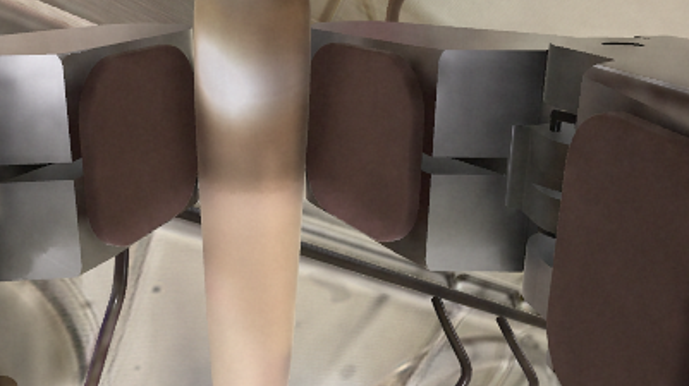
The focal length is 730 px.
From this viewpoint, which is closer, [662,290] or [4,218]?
[662,290]

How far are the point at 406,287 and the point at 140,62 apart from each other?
0.555 ft

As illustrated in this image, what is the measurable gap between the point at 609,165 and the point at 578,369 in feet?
0.070

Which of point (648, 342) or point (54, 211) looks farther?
point (54, 211)

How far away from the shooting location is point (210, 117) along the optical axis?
119 millimetres

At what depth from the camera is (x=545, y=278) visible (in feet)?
0.329

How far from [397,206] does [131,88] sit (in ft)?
0.144

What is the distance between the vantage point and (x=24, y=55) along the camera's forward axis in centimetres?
9.4

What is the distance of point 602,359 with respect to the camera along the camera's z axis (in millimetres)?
70

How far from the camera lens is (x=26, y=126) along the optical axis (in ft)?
0.316

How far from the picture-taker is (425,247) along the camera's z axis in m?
0.111

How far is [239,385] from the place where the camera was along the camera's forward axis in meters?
0.166

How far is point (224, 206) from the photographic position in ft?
0.427

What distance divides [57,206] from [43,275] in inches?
0.43

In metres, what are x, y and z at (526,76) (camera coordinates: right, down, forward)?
(0.025, -0.016, 0.103)

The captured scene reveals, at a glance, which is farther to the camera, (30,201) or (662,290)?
(30,201)

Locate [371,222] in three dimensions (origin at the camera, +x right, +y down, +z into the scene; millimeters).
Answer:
(4, 5, 117)

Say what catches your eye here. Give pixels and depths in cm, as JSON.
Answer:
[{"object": "black wire grate", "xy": [469, 299], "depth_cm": 27.6}, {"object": "wooden spatula", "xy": [253, 122], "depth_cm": 11.7}]
